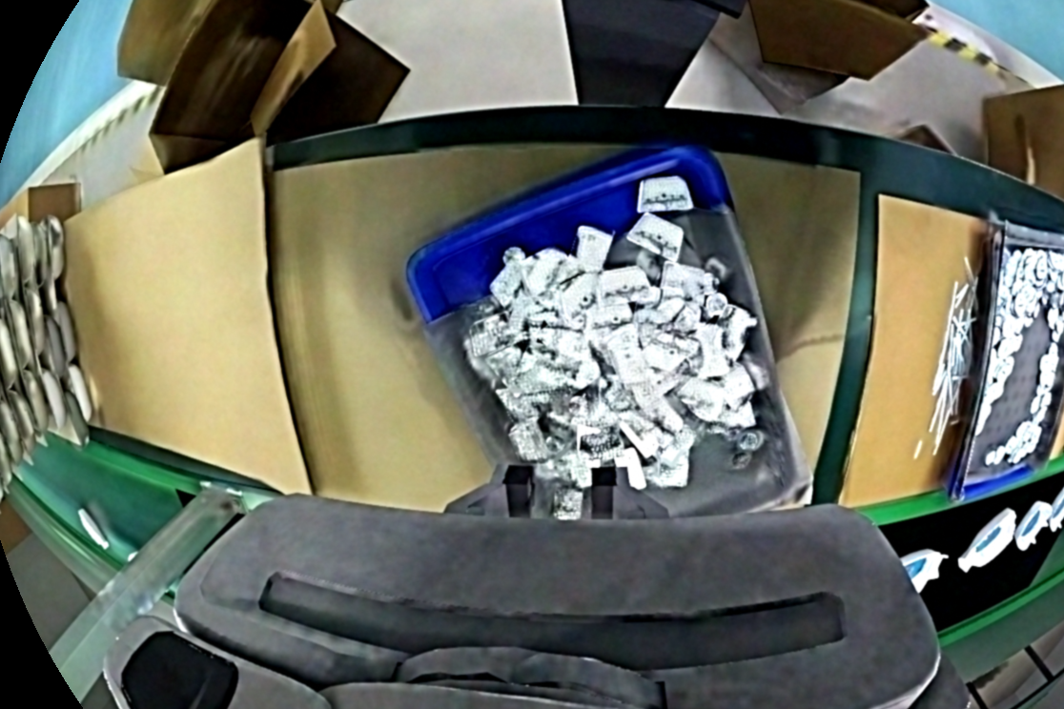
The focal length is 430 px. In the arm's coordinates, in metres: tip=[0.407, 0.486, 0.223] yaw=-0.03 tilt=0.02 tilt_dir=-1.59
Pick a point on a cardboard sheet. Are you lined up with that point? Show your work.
Cardboard sheet: at (919, 319)
Spot straight below the gripper: (577, 364)
Gap right in the picture ≈ 0.328 m
Gap up in the picture ≈ 0.033 m
Picture right, in the arm's axes = (cos(yaw), sin(yaw)) = (cos(-0.03), sin(-0.03)) = (1.000, -0.030)
Picture up, in the arm's axes = (-sin(yaw), cos(yaw)) = (0.030, 1.000)
Move = gap right × picture right + gap up × picture up = 0.328 × (1.000, -0.030) + 0.033 × (0.030, 1.000) = (0.329, 0.023) m
New position = tip + move = (0.407, 0.486) + (0.329, 0.023) = (0.736, 0.509) m
Length of the move = √(0.329² + 0.023²) = 0.330 m
Lined up (within 0.02 m)? 0.330 ≥ 0.02, so no
